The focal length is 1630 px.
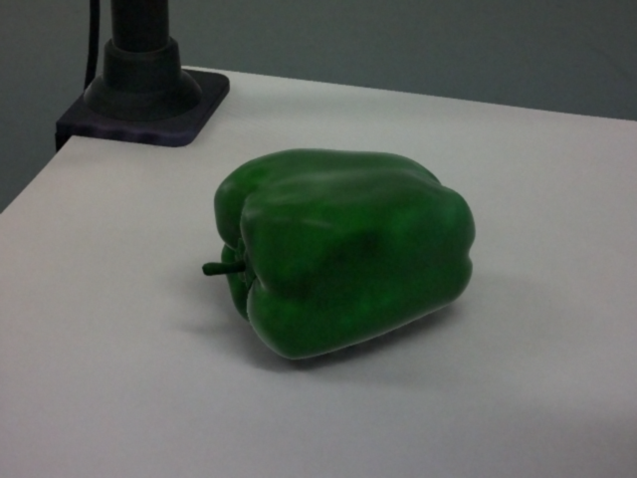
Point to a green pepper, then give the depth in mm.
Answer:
(333, 221), 565 mm

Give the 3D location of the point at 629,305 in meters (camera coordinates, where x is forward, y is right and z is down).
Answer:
(0.637, 0.121, 0.026)

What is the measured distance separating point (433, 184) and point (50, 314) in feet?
0.51

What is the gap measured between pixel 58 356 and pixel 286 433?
0.10m

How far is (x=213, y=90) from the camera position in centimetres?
78.9

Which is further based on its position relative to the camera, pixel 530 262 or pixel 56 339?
pixel 530 262

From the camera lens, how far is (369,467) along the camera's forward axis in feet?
1.79

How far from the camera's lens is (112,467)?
54.4cm

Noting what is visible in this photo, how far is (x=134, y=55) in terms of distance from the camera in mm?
755

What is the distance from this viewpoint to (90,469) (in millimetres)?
543

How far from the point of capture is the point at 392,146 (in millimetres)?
752

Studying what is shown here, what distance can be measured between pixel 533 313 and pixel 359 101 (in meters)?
0.20

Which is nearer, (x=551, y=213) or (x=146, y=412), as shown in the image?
(x=146, y=412)

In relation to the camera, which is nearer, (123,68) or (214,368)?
(214,368)

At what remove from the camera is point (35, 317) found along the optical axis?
2.044 ft

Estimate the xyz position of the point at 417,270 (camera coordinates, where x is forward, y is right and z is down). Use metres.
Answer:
(0.590, 0.036, 0.011)

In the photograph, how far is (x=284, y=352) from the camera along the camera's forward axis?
0.59 metres

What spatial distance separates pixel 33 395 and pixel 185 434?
60 mm
